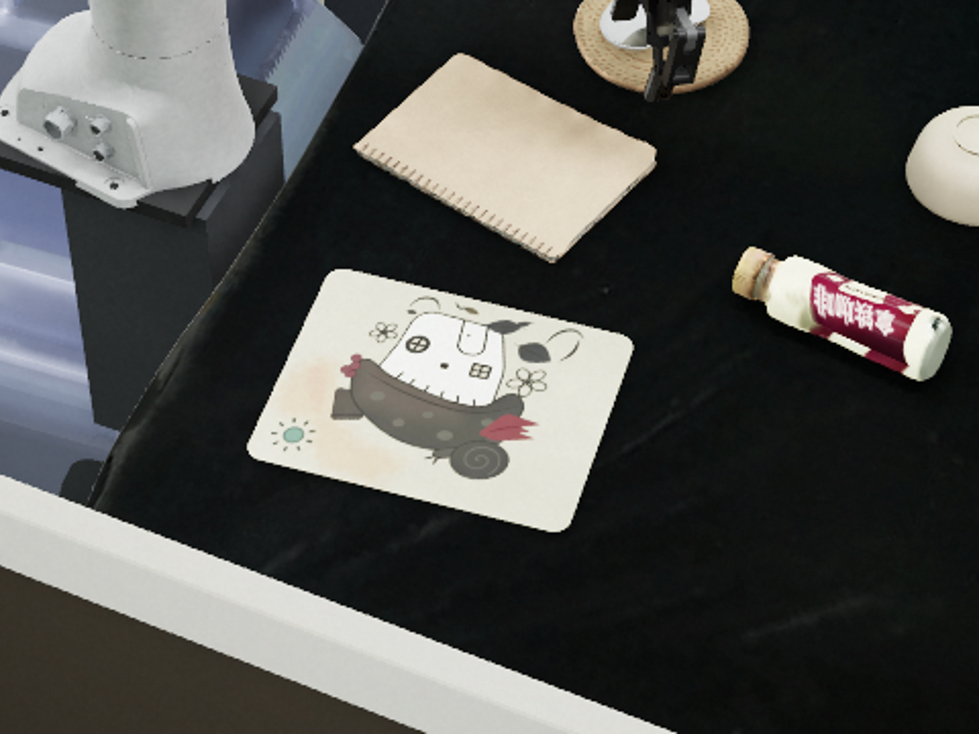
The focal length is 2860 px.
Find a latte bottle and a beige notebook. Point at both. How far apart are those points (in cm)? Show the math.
Latte bottle: pixel (912, 349), depth ≈ 224.8 cm
Beige notebook: pixel (472, 141), depth ≈ 245.2 cm
Offset in the image plane ≈ 38.8 cm
Depth offset = 245.2 − 224.8 = 20.4 cm
Straight-line distance = √(offset in the image plane² + depth offset²) = √(38.8² + 20.4²) = 43.8 cm
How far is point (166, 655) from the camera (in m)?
0.918
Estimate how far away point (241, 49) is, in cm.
266.2
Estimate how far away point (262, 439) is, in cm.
221.9
